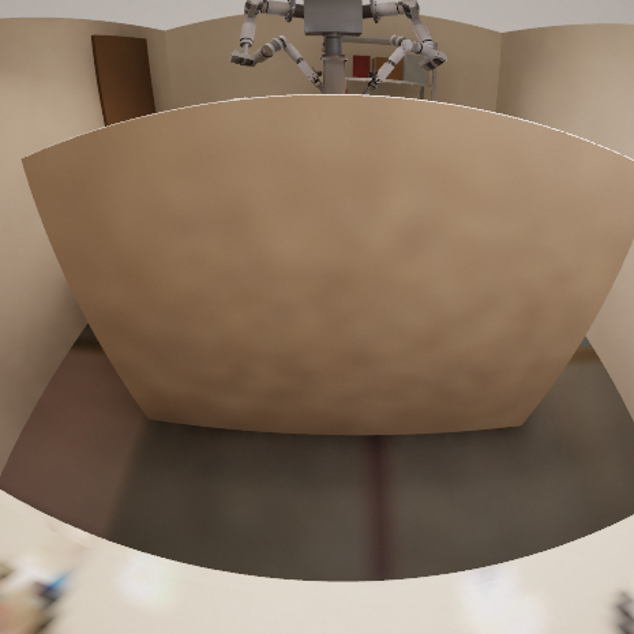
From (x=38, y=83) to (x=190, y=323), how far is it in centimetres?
192.0

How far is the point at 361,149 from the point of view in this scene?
622 mm

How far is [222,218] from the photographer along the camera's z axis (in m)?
0.737

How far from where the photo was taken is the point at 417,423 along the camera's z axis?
1.300 meters

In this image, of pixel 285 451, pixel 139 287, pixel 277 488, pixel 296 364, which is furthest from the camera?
pixel 285 451

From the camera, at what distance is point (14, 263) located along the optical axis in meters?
1.235

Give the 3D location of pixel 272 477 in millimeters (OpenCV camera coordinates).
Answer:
(-180, 659, 1216)

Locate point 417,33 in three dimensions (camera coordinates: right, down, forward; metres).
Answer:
(0.568, -1.547, 1.248)

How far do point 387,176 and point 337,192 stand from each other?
11.9cm

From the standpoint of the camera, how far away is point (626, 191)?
1.908 feet

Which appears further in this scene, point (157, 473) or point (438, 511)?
point (157, 473)

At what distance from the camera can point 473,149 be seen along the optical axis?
597 mm

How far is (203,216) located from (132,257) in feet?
0.876

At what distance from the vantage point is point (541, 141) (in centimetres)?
55.5

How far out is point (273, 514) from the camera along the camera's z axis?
3.588ft

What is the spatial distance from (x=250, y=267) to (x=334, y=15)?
1.592 meters

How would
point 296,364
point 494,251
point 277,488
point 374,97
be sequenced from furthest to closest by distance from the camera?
1. point 277,488
2. point 296,364
3. point 494,251
4. point 374,97

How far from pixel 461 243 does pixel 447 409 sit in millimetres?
759

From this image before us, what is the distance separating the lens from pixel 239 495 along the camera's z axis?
1.149m

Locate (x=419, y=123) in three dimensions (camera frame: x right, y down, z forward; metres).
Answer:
(0.216, -0.402, 0.574)

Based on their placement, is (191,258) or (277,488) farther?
(277,488)

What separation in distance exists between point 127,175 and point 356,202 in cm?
56.1

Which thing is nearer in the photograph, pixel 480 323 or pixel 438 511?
pixel 480 323
